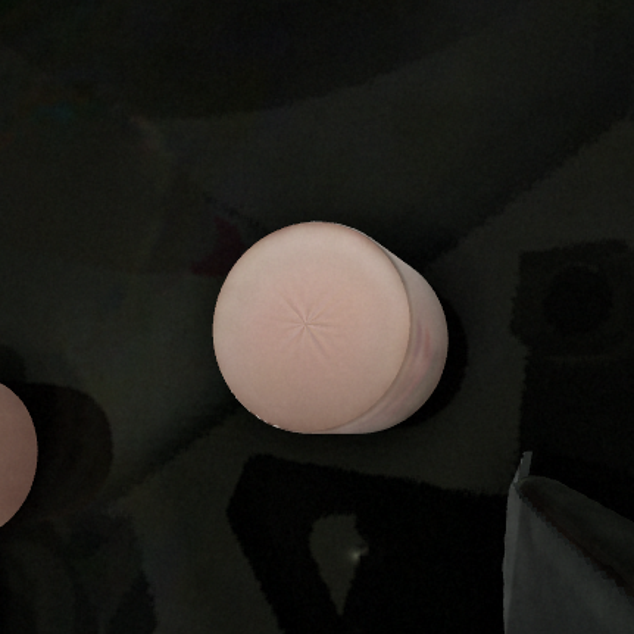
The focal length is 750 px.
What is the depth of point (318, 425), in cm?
8.0
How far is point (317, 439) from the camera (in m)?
0.101
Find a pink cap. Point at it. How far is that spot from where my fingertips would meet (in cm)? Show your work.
Where the fingertips would meet: at (229, 538), depth ≈ 7.4 cm
Pink cap: at (380, 339), depth ≈ 7.9 cm
Ahead = object depth − fingertip depth = 7.9 − 7.4 = 0.5 cm
Right of the fingertips ≈ 1.5 cm
Down from the fingertips ≈ -1.9 cm
Straight-line distance = √(ahead² + right² + down²) = √(0.5² + 1.5² + (-1.9)²) = 2.5 cm
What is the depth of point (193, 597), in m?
0.103
